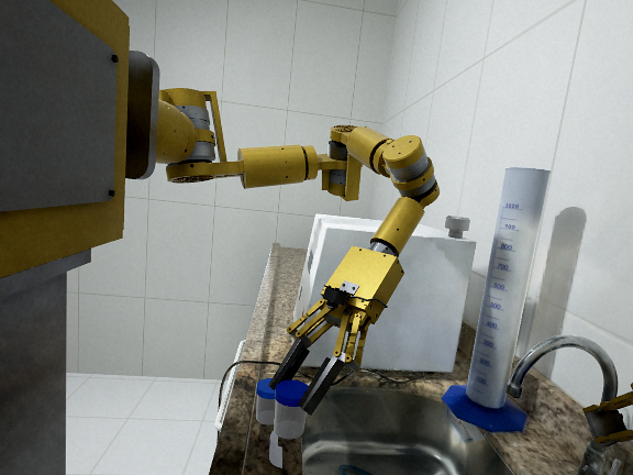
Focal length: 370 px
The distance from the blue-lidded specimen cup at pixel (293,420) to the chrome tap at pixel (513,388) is 0.280 m.
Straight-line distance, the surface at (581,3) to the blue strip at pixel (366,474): 0.978 m.
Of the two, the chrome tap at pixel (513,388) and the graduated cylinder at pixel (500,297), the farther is the graduated cylinder.
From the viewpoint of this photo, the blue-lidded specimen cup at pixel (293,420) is 0.452 m away.
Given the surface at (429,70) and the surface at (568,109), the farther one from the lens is the surface at (429,70).
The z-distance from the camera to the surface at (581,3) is 0.682 m.
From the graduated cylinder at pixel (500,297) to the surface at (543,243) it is 0.186 m.
